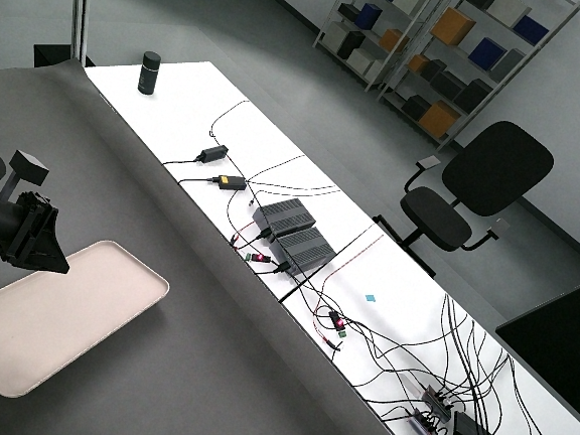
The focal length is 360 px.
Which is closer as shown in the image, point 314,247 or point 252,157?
point 314,247

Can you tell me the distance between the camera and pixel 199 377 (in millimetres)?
855

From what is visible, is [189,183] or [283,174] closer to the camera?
[189,183]

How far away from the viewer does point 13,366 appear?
0.645 meters

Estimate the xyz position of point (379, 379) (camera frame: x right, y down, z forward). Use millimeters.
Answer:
(267, 487, 1112)

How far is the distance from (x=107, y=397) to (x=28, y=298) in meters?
0.281

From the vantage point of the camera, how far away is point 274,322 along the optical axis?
1.049m

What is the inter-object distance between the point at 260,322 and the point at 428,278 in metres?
0.847

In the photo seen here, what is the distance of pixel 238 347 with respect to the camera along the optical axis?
94.8 cm

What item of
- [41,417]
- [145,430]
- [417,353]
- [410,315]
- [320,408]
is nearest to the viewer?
[41,417]

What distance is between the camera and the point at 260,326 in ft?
3.345

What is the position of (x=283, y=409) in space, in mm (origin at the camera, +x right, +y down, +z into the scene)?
(-18, 478, 902)

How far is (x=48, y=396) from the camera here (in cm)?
69.2

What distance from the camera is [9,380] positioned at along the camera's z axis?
624 mm

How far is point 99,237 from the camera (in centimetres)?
96.0

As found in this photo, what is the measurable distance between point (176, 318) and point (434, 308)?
3.300ft

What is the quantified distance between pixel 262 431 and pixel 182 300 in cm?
37.4
